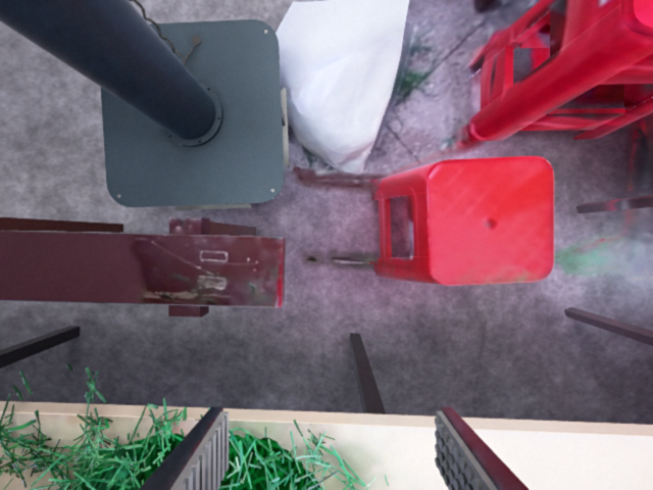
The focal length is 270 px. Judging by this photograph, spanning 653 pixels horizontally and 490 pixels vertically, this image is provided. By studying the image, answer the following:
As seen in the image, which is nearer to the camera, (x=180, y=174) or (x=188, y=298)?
(x=188, y=298)

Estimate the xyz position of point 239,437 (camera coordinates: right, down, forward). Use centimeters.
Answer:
(-9.3, 20.4, 28.9)

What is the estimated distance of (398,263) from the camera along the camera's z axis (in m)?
0.813

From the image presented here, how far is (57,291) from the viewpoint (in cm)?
54.9

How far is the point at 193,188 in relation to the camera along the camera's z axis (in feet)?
2.646

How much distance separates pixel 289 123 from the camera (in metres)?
1.015

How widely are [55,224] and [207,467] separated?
3.474 ft

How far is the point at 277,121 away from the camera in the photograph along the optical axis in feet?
2.616

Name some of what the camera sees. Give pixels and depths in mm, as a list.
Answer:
- dark maroon bench (30, 259): 548 mm
- red plastic stool (459, 229): 612 mm

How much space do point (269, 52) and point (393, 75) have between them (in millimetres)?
449

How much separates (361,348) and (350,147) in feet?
2.310

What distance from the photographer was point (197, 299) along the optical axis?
0.548 m

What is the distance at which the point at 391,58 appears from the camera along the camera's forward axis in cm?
96.0

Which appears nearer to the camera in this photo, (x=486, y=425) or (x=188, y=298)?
(x=486, y=425)

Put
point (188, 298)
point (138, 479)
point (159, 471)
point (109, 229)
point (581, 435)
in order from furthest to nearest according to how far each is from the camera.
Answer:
point (109, 229)
point (188, 298)
point (581, 435)
point (138, 479)
point (159, 471)

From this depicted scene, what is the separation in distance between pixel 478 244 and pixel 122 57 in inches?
30.34

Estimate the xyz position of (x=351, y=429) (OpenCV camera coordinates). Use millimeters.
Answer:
(27, 195, 289)

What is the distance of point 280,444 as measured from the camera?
29.0 cm
